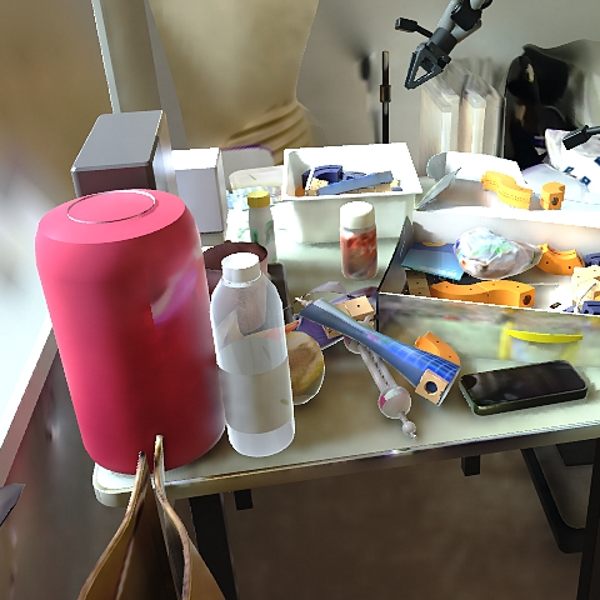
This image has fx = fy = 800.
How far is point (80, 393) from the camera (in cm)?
93.4
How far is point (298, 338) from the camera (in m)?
1.08
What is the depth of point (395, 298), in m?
1.18
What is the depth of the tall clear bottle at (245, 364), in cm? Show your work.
Actual span ≈ 8.6 cm
Endpoints: (217, 369), (288, 359)
Span in the image = √((288 - 217)² + (369 - 359)²) = 72 px
Distance from the camera = focal length × actual span / span in the image = 800 × 8.6 / 72 = 95.6 cm
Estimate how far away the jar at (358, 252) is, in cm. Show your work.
Actual span ≈ 6.3 cm
Endpoints: (341, 252), (377, 252)
Span in the image = 377 - 341 = 36 px
Distance from the camera = focal length × actual span / span in the image = 800 × 6.3 / 36 = 140.0 cm
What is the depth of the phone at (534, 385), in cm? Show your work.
Actual span ≈ 16.9 cm
Endpoints: (465, 397), (582, 378)
Span in the image = √((582 - 465)² + (397 - 378)²) = 119 px
Distance from the camera = focal length × actual span / span in the image = 800 × 16.9 / 119 = 113.6 cm
